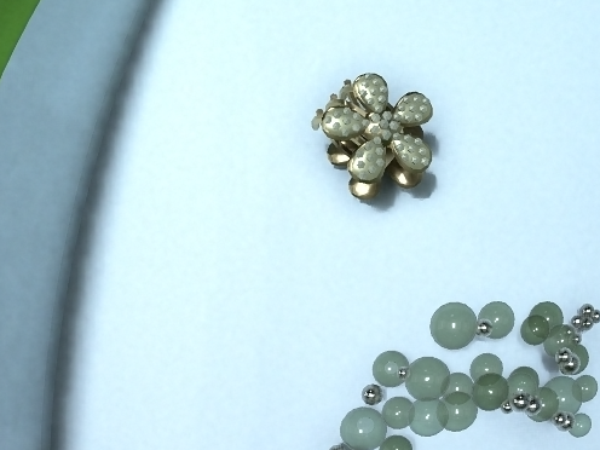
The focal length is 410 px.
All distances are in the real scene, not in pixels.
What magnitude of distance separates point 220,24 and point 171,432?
100 mm

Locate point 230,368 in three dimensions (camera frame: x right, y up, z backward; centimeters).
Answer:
(-1.3, -2.7, -7.5)

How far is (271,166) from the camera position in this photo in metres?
0.085

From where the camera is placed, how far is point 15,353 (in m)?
0.072

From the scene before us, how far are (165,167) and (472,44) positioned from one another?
76 millimetres

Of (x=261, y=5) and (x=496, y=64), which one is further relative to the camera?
(x=261, y=5)

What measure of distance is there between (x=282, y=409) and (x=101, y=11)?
0.107 meters

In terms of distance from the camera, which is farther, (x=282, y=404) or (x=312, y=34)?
(x=312, y=34)

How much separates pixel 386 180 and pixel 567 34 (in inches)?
2.35

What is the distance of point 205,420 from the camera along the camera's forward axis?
7.3 centimetres

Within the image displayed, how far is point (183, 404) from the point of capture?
7.4 centimetres

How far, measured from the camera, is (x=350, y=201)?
7.9 cm

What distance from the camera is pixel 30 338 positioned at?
0.077 metres

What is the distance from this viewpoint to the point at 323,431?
0.067 meters

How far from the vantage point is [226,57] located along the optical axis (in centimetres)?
9.7

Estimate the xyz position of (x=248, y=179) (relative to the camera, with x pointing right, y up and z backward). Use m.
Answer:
(-0.011, 0.009, -0.085)
